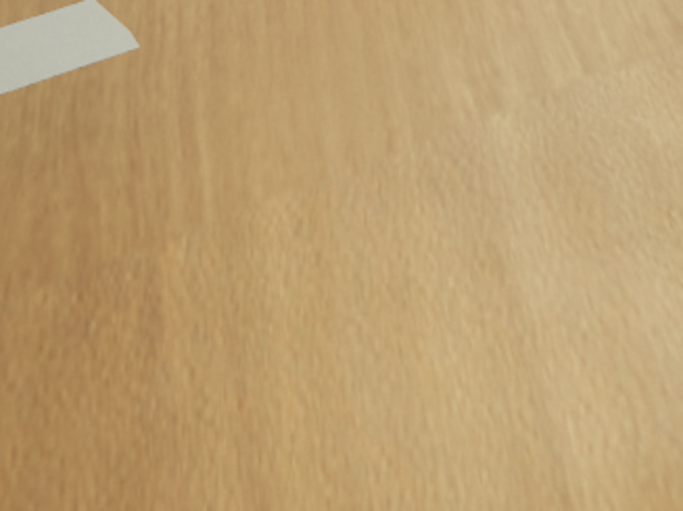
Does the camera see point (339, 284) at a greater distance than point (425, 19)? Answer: No
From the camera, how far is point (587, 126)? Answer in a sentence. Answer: The estimated depth of point (587, 126) from the camera is 33.4cm.
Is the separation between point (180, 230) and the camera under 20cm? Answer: No
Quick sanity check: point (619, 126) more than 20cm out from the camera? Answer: Yes
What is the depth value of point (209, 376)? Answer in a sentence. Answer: From the viewpoint of this photo, point (209, 376) is 31.8cm away.
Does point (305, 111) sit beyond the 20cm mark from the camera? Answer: Yes
